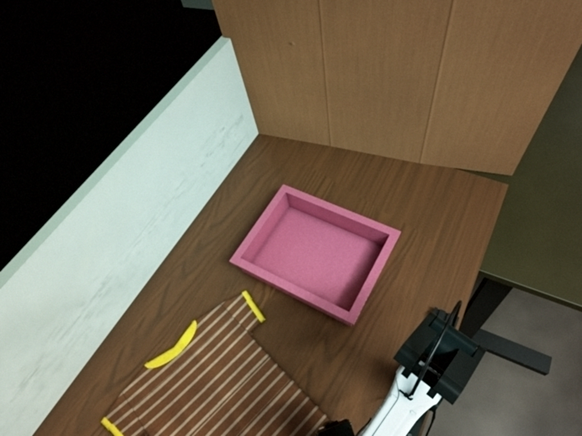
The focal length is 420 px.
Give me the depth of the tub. approx. 4.0 ft
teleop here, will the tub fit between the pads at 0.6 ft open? nope
